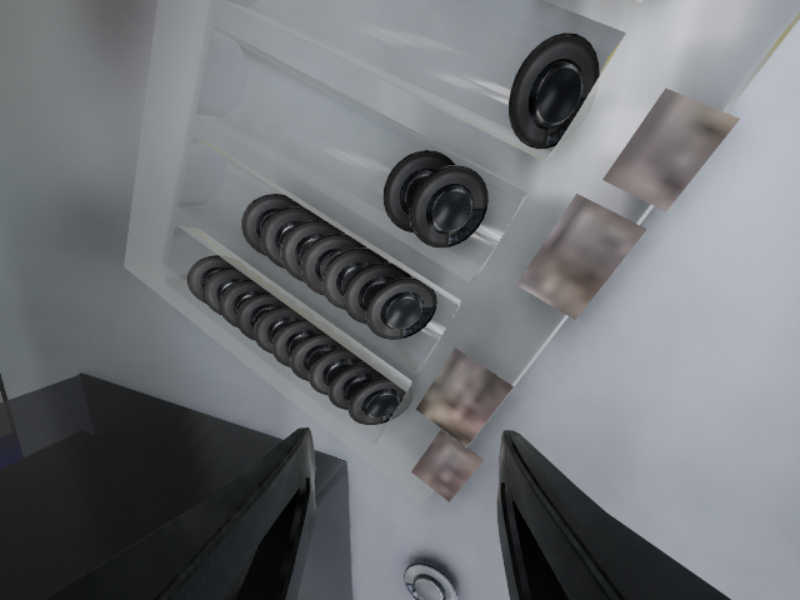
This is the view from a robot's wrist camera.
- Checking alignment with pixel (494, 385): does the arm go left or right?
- Right
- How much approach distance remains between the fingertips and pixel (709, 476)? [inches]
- 1.4in
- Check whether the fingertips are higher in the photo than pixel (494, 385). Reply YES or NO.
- NO
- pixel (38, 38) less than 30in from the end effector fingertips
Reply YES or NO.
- YES
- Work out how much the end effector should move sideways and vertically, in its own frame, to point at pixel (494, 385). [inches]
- Right by 1.3in, down by 0.4in
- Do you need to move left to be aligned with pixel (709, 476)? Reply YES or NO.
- NO
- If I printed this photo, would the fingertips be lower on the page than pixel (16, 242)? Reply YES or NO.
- YES
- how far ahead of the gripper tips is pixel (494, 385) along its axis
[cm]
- 4.4cm
